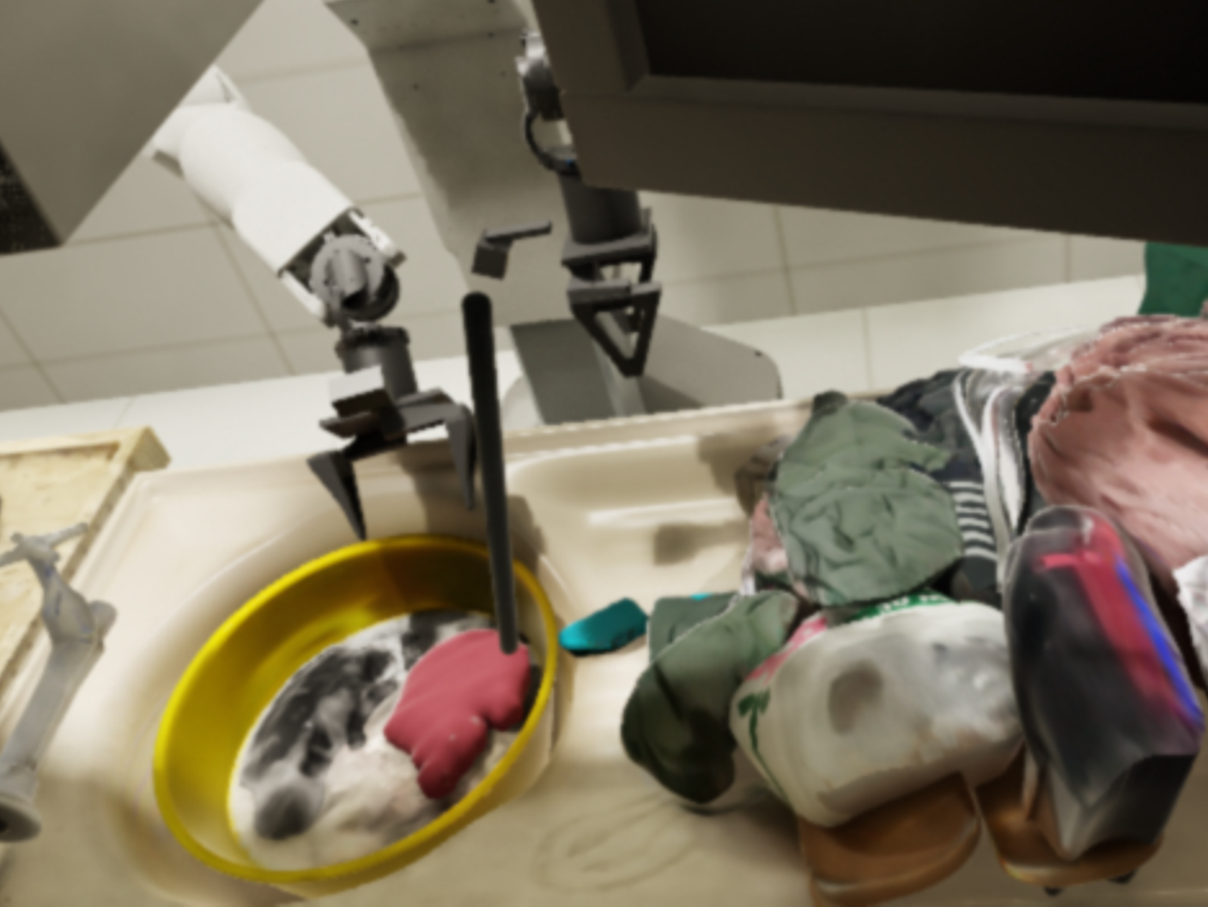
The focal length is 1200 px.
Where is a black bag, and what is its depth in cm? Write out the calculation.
Location: (1116, 666)
Edge pixels: (1087, 508), (1121, 836)
Span in pixels = √((1121 − 1087)² + (836 − 508)²) = 330 px
True span ≈ 18.1 cm
Depth = focal length × true span ÷ span in pixels = 1200 × 18.1 ÷ 330 = 65.8 cm
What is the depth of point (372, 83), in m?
2.365
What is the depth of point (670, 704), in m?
0.859
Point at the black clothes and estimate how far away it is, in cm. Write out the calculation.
Location: (276, 753)
Edge pixels: (252, 822), (371, 641)
Span in pixels = √((371 − 252)² + (822 − 641)²) = 217 px
True span ≈ 18.2 cm
Depth = focal length × true span ÷ span in pixels = 1200 × 18.2 ÷ 217 = 100.6 cm
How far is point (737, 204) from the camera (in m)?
2.518
